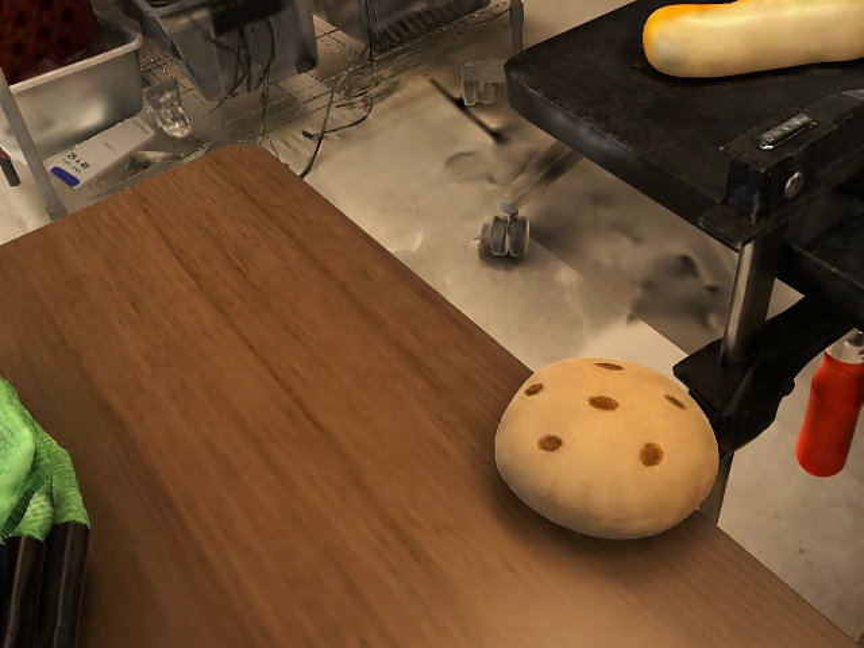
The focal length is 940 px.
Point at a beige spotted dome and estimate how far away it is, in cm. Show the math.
Pixel: (637, 440)
Edges: (508, 405), (709, 491)
Span in the image = √((709 − 508)² + (491 − 405)²) = 219 px
Real span ≈ 5.3 cm
Distance = focal length × real span / span in the image = 940 × 5.3 / 219 = 22.7 cm
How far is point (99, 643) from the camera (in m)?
0.23
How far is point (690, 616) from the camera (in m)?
0.22
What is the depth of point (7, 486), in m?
0.23
